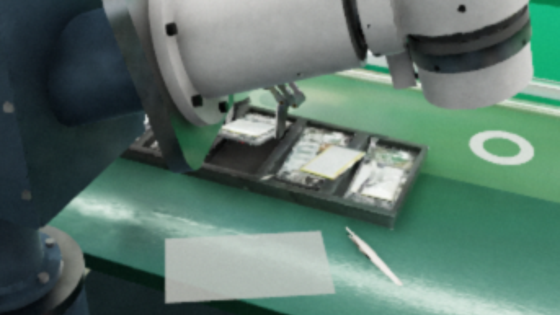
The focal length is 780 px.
- How far is point (255, 139) from where the picture was taken? Round it. Reply in plain English.
- Point (255, 139) lies at roughly 111 centimeters from the camera.
- How far is the disassembled phone at pixel (293, 172) from where the picture was taken? Round it. Reply in plain English.
- The disassembled phone at pixel (293, 172) lies at roughly 112 centimeters from the camera.
- How far is the black tray at pixel (235, 170) from where the picture was taken? Round it. Reply in plain English.
- The black tray at pixel (235, 170) lies at roughly 114 centimeters from the camera.
- How far is the pale flat bag at pixel (240, 275) from where the picture was taken? Round it. Reply in plain English.
- The pale flat bag at pixel (240, 275) lies at roughly 96 centimeters from the camera.
- How far is point (405, 203) from where the picture was taken? Round it. Reply in plain English.
- Point (405, 203) lies at roughly 110 centimeters from the camera.
- How far is the silver battery at pixel (328, 165) from where the picture was taken? Round it. Reply in plain English.
- The silver battery at pixel (328, 165) lies at roughly 113 centimeters from the camera.
- If you measured from the camera, would point (214, 20) or point (266, 134) be closer? Reply in plain English.
- Checking point (214, 20) against point (266, 134), the one with less depth is point (214, 20).
